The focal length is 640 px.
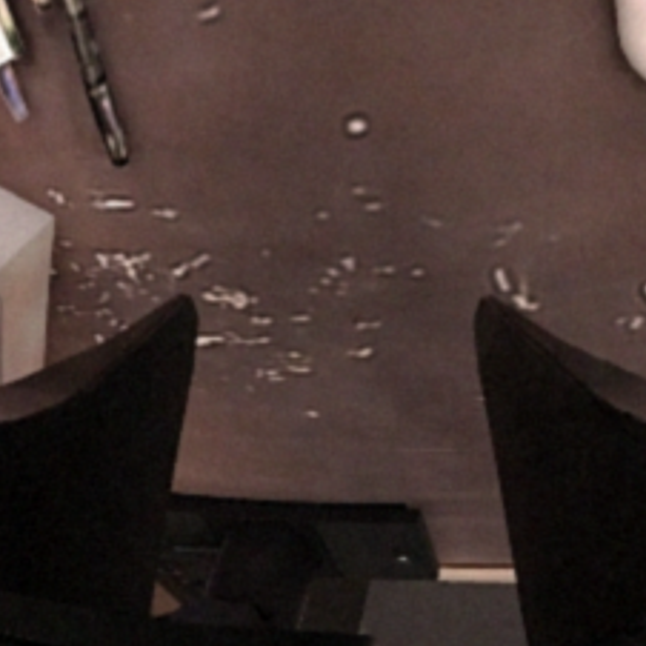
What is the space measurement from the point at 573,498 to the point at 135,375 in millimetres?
74

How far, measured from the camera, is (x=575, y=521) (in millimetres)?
91

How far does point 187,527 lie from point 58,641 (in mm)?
430

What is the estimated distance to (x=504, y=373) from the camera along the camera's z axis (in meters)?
0.127

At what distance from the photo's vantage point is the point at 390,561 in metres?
0.398

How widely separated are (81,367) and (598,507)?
79 mm

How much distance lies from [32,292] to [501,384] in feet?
0.869

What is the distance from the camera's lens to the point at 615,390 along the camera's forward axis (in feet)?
0.282

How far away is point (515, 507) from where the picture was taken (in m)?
0.121

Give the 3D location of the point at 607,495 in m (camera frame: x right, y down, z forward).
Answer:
(0.038, 0.025, 0.080)

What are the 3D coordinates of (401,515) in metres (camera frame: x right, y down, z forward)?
(0.045, 0.115, 0.369)

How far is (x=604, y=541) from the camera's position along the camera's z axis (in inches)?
3.18

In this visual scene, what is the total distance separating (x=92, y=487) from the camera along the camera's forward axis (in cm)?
9.2

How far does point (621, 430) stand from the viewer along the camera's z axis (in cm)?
7.6

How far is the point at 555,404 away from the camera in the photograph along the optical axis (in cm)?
9.9

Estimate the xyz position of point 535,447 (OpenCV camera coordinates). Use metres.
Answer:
(0.037, 0.023, 0.109)
